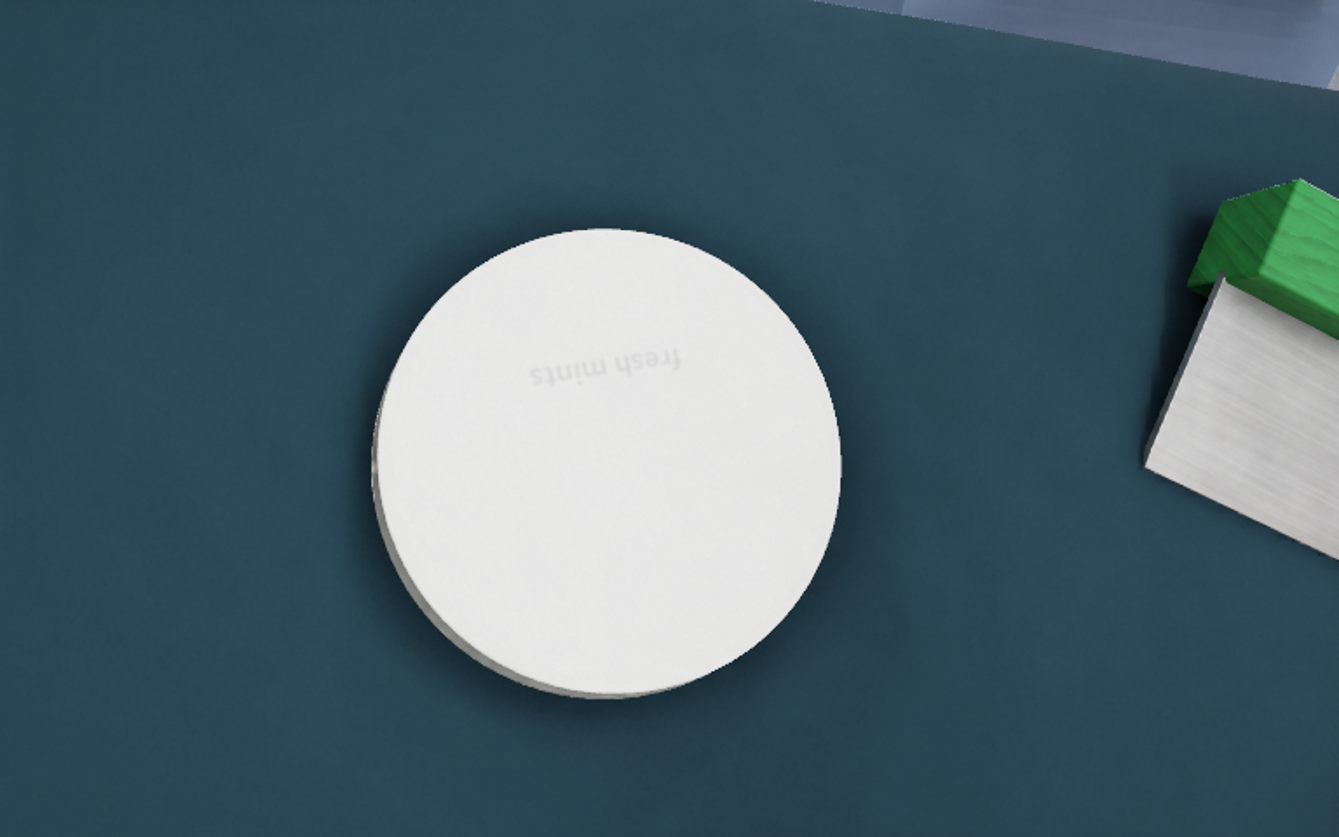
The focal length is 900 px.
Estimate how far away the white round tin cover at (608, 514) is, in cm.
14.4
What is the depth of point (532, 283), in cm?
14.5
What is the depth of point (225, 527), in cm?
15.0
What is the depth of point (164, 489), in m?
0.149
